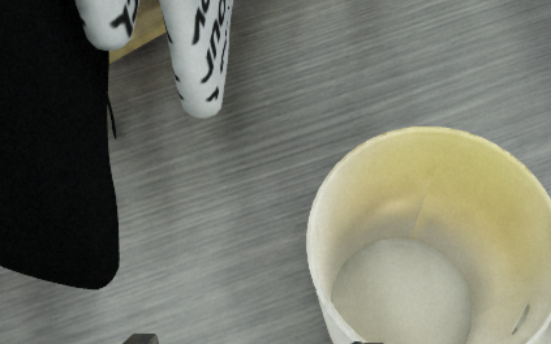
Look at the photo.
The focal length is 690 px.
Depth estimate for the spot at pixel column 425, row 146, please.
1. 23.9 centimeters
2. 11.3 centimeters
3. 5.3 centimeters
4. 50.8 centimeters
1.

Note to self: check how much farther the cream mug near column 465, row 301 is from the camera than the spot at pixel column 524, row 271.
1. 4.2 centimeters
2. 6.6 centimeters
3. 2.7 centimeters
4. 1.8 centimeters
2.

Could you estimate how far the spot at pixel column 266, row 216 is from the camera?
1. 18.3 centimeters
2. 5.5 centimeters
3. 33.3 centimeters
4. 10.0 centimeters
3.

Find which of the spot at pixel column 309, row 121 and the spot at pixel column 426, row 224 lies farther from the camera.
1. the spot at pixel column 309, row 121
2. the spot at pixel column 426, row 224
1.

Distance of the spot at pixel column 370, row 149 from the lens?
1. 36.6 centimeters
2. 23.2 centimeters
2.

